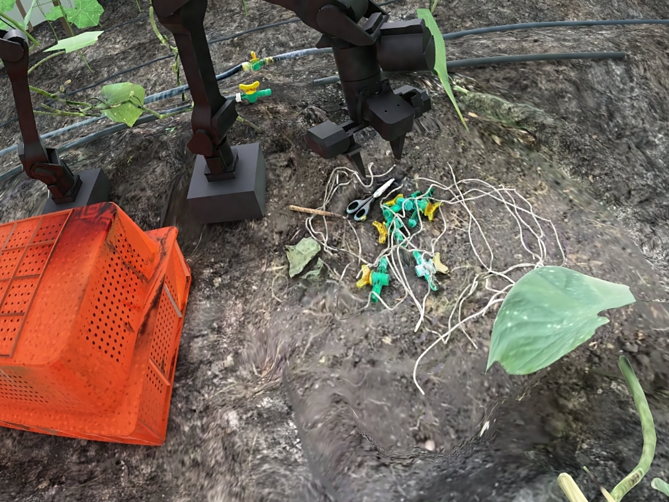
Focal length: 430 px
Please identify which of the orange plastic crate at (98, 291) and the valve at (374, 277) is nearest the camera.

That would be the orange plastic crate.

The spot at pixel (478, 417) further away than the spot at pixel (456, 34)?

No

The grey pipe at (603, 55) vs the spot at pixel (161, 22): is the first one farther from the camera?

Yes

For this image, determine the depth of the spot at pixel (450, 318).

The depth is 26.9 inches.

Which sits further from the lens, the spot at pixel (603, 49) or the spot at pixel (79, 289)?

The spot at pixel (603, 49), it's more distant.

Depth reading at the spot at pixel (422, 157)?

The depth is 35.9 inches.

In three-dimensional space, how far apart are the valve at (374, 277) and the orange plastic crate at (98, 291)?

Close to 18.1 inches.

